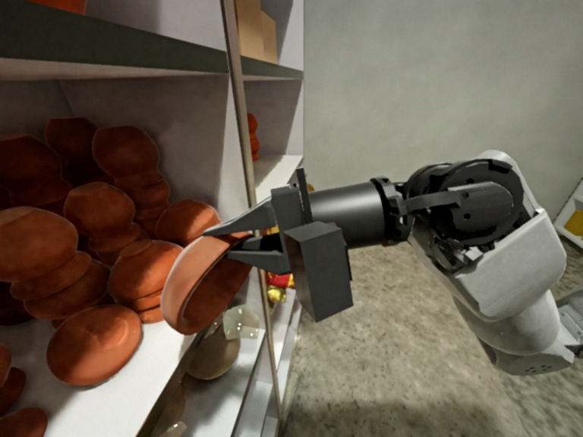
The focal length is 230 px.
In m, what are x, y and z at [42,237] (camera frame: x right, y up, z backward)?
(-0.277, -0.021, -0.250)

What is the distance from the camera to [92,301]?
0.307m

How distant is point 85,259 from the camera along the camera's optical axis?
1.003 feet

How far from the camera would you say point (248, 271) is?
27.7 centimetres

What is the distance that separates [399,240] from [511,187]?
8.5 centimetres

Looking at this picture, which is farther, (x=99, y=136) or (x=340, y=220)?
(x=99, y=136)

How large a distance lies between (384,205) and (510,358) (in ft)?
1.299

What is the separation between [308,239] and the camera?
101mm

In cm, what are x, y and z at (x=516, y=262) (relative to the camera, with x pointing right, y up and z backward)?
(19.3, -3.8, -19.3)

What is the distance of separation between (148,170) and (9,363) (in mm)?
284

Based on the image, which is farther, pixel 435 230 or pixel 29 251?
pixel 29 251

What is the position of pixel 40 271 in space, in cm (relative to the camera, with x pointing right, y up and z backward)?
(-28.6, -6.0, -25.7)

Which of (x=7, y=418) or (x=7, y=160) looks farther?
(x=7, y=160)

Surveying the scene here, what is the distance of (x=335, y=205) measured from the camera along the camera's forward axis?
0.177 metres

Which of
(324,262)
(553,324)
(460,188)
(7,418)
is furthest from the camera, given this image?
(553,324)

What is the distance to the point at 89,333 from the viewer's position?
0.251 m

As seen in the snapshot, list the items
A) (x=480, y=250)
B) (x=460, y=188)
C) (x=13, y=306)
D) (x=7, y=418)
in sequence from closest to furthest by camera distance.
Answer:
1. (x=460, y=188)
2. (x=480, y=250)
3. (x=7, y=418)
4. (x=13, y=306)

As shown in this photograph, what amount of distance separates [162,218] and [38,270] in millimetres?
157

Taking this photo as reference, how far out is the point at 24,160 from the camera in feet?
0.977

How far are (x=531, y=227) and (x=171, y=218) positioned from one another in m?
0.440

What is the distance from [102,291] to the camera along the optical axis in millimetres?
316

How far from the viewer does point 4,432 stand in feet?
0.673

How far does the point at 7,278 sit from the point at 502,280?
0.494 meters
